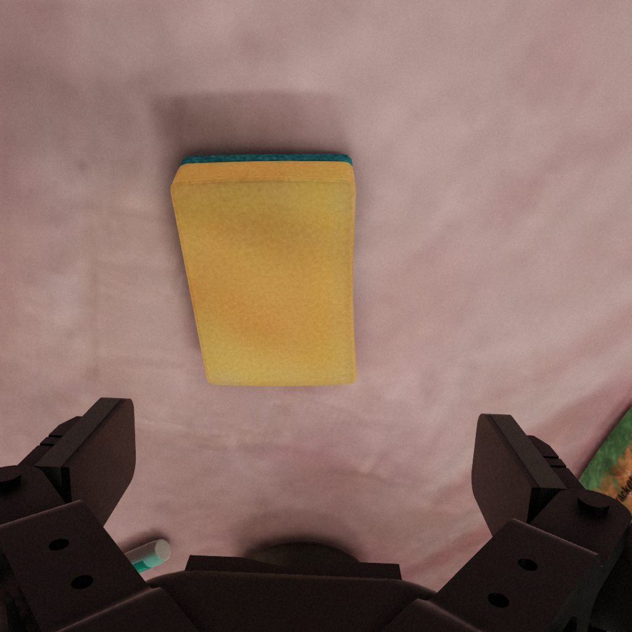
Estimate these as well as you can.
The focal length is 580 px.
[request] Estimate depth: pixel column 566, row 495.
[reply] ~10.3 cm.
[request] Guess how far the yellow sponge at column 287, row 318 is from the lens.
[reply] ~25.0 cm.
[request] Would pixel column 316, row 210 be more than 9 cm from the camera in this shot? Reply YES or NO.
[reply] YES.
